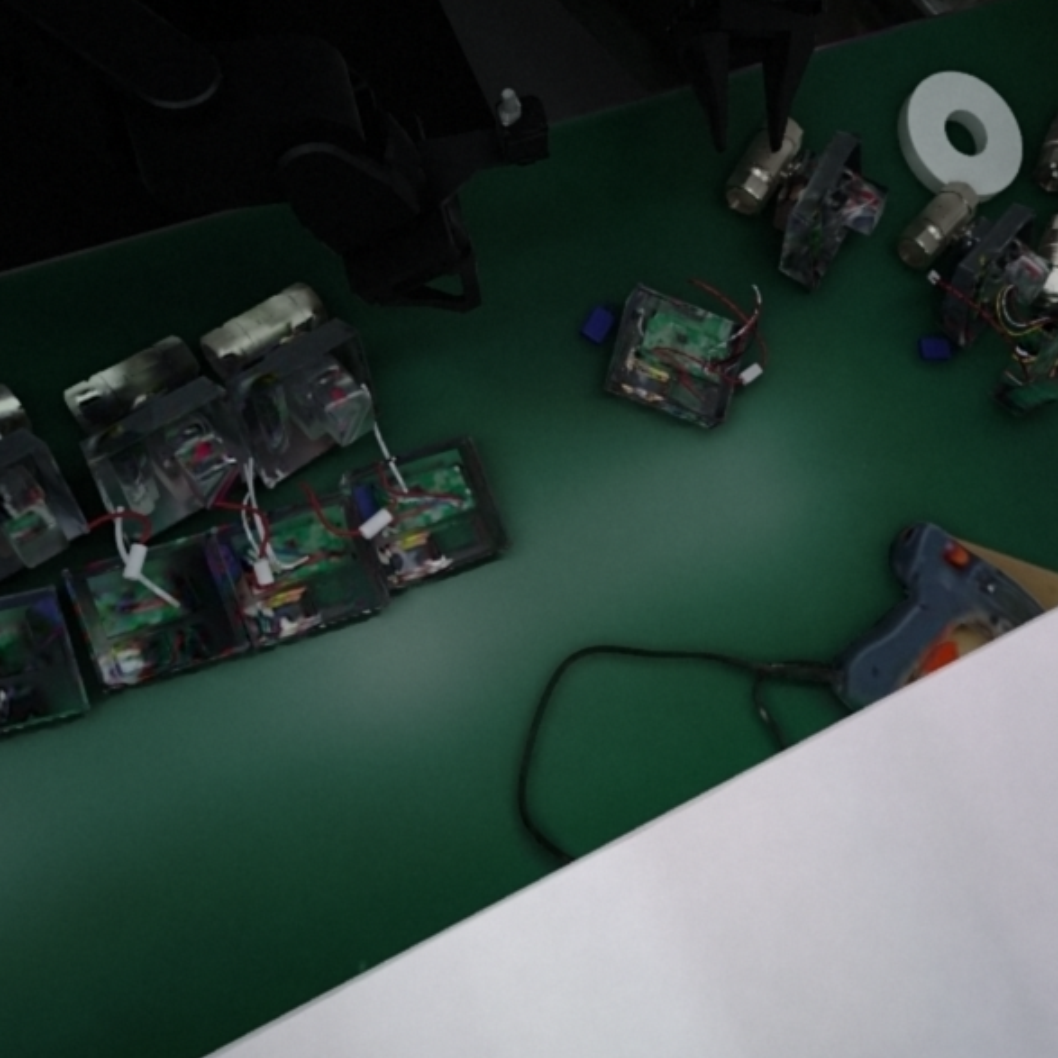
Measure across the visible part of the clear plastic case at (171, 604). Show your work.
Real size: about 9.0 cm
Edges: (83, 632), (229, 587)
Apparent size = sqrt((229 - 83)^2 + (632 - 587)^2) = 153 px
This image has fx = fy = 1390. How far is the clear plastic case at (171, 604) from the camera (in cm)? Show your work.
Depth = focal length * real size / apparent size = 1390 * 9.0 / 153 = 81.8 cm
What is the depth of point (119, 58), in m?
0.670
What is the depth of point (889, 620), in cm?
105.8
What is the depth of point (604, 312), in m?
1.031
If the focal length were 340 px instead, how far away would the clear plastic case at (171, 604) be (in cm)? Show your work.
Depth = focal length * real size / apparent size = 340 * 9.0 / 153 = 20.0 cm
